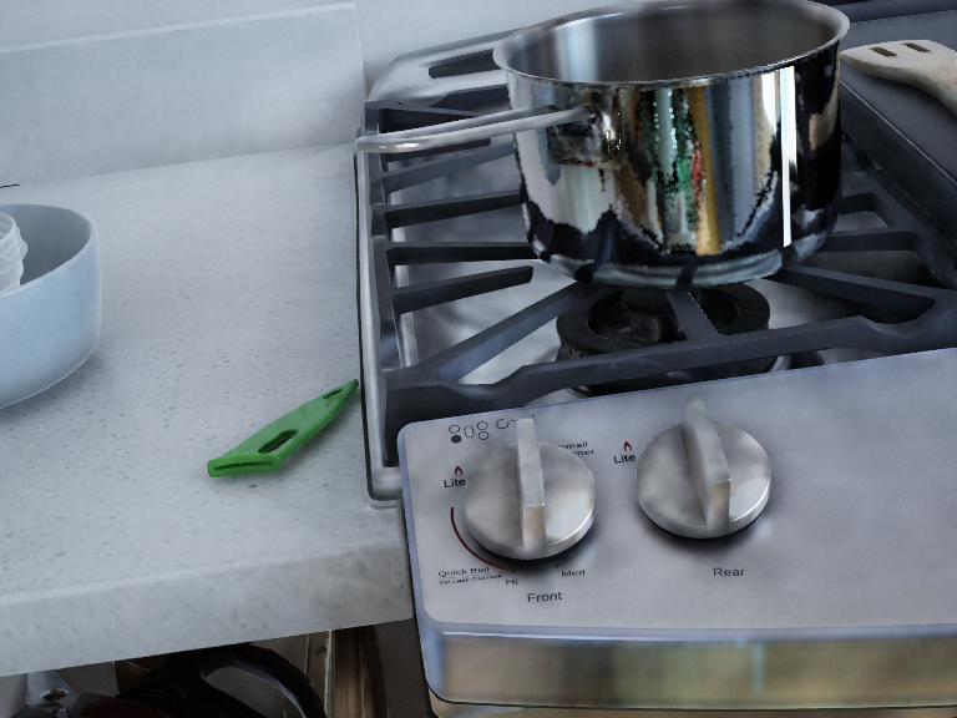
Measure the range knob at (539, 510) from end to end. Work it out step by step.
Physical span ≈ 5.3 cm
Endpoints: (479, 462), (580, 543)
Apparent span = √((580 − 479)² + (543 − 462)²) = 129 px
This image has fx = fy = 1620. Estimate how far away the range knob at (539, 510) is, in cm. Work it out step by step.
Distance = focal length × physical span / apparent span = 1620 × 5.3 / 129 = 66.6 cm
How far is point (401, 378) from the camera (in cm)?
70.6
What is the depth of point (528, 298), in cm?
97.5
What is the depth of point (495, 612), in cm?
61.3
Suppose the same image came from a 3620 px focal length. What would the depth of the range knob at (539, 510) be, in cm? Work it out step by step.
Distance = focal length × physical span / apparent span = 3620 × 5.3 / 129 = 148.7 cm
